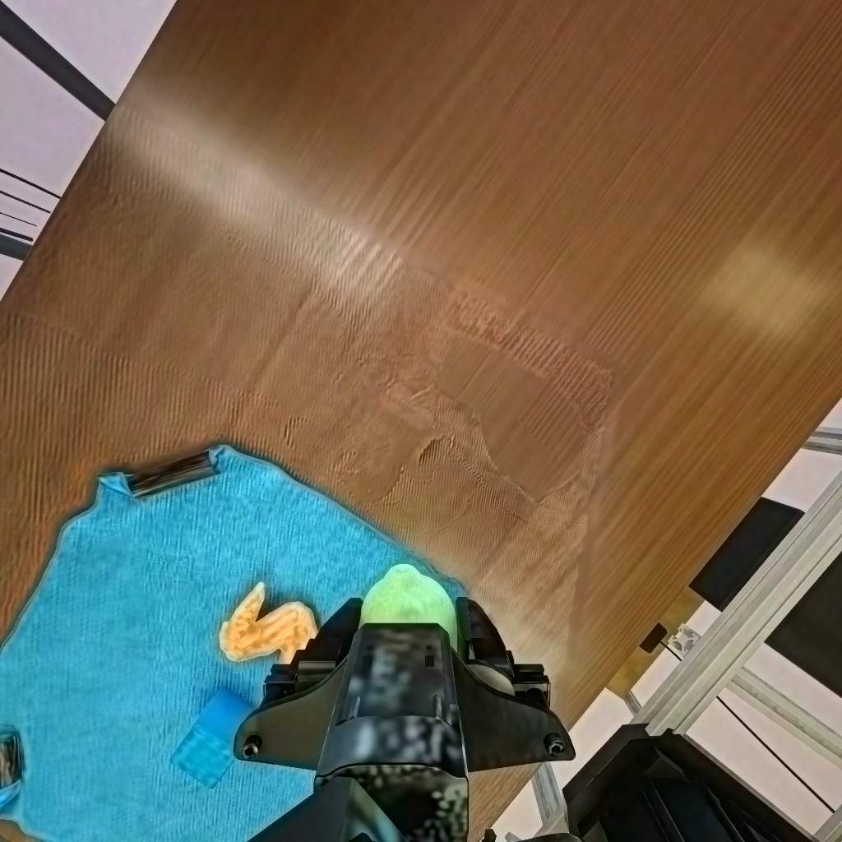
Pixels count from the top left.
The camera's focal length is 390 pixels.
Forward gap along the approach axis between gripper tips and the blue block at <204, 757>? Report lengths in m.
0.025 m

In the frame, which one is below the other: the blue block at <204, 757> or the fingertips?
the blue block at <204, 757>

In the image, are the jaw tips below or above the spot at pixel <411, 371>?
below

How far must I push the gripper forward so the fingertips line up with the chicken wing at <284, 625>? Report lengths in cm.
3.7 cm

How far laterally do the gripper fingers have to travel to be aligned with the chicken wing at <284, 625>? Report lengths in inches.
left: 2.8 in

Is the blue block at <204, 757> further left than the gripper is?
yes

